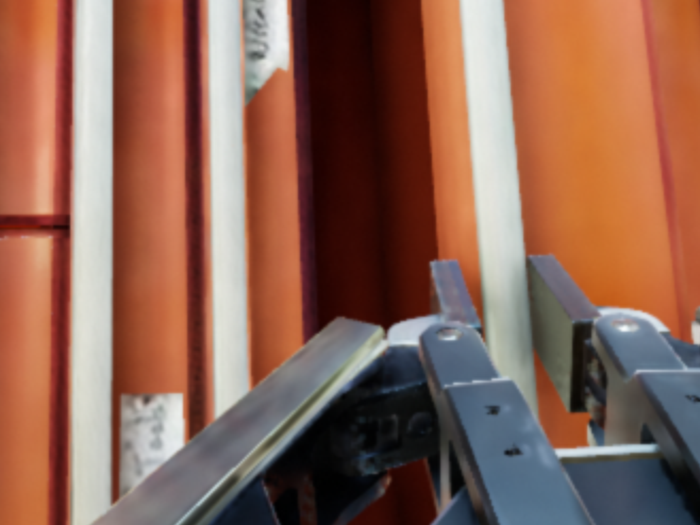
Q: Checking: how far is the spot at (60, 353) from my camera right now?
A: 23.2 centimetres
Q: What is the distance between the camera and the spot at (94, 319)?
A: 22.4 centimetres
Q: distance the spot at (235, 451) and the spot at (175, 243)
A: 17.1 centimetres
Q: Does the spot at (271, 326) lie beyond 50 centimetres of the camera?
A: no
